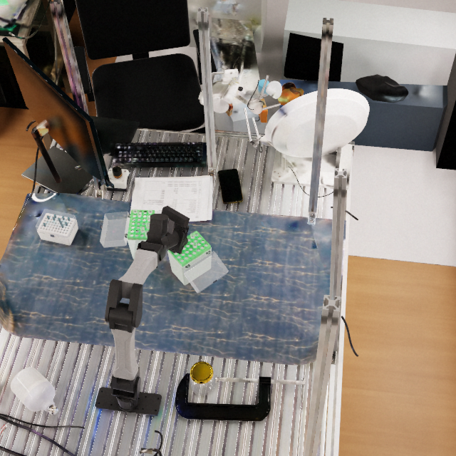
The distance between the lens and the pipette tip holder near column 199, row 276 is 260 centimetres.
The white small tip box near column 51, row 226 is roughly 14 centimetres across.
